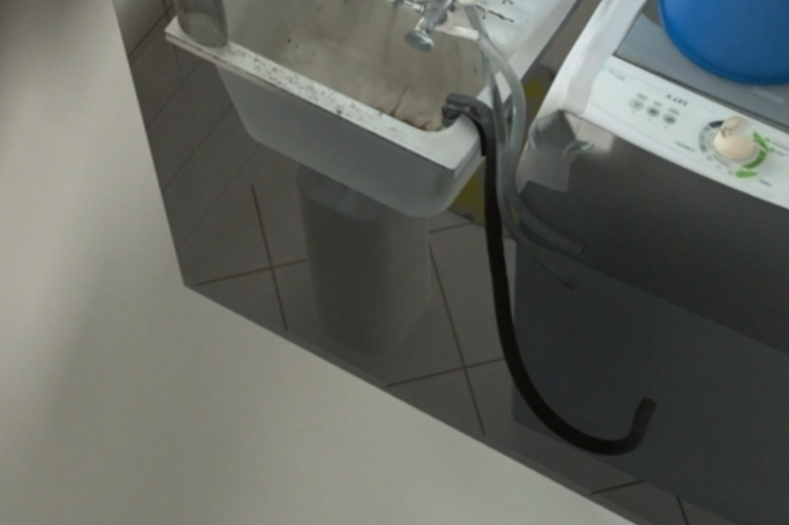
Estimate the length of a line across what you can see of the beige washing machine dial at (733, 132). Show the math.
Real size ≈ 6.1 cm
Endpoints: (732, 159), (734, 116)
Size in the image = sqrt((734 - 732)^2 + (159 - 116)^2) = 43 px
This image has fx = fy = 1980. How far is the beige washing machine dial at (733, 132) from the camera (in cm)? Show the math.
Distance = focal length * real size / size in the image = 1980 * 6.1 / 43 = 280.9 cm
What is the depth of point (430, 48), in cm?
270.9
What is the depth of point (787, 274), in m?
2.789
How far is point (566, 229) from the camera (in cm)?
297.7
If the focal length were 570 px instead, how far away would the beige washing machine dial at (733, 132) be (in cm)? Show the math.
Distance = focal length * real size / size in the image = 570 * 6.1 / 43 = 80.9 cm
